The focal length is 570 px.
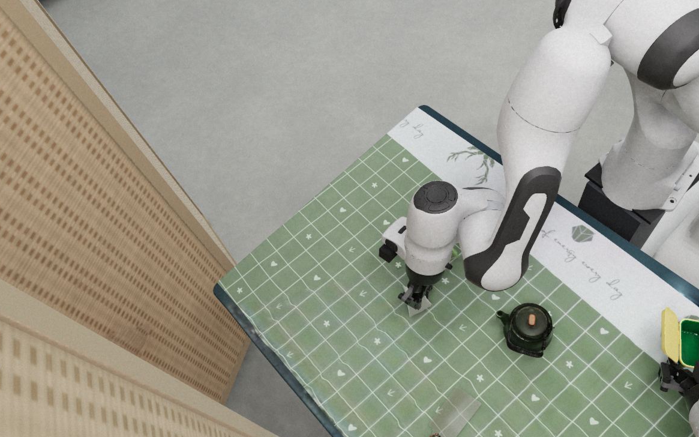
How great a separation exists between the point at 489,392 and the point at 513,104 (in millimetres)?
592

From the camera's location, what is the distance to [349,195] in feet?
4.486

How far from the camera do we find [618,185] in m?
1.220

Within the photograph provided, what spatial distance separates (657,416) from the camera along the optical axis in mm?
1046

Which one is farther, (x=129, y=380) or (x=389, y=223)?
(x=389, y=223)

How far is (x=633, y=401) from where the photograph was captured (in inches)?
41.85

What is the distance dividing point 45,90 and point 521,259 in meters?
0.820

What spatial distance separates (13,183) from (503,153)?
2.533ft

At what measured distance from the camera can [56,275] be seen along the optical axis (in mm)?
1046

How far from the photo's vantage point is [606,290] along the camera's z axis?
3.828ft

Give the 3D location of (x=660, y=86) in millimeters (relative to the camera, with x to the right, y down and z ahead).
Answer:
(379, -160, 701)

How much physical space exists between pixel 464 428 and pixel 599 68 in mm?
699

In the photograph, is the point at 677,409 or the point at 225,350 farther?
the point at 225,350

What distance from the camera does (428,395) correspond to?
1.122 meters

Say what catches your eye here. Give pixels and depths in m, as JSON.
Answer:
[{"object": "dark green pot", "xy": [512, 339], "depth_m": 1.114}, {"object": "dark pot lid", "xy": [534, 320], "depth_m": 1.090}, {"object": "translucent card holder", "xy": [456, 413], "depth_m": 1.095}]

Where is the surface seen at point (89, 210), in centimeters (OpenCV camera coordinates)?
(-50.2, -1.6, 109.0)

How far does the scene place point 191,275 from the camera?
1.503 metres

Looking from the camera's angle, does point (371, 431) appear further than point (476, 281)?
Yes
